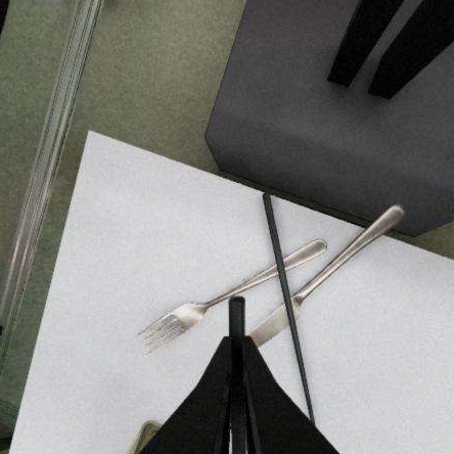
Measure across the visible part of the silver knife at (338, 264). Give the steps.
Actual size ≈ 13.1 cm
Opposite edges: (292, 308), (403, 205)
Size in the image = √((403 - 292)² + (308 - 205)²) = 151 px
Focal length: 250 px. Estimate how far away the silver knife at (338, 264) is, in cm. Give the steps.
Distance from the camera = focal length × actual size / size in the image = 250 × 13.1 / 151 = 21.7 cm
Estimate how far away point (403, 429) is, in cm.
23.7
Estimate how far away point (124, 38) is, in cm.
84.5
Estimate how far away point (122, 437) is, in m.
0.28
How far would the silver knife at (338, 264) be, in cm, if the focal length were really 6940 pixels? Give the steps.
Distance from the camera = focal length × actual size / size in the image = 6940 × 13.1 / 151 = 602.1 cm
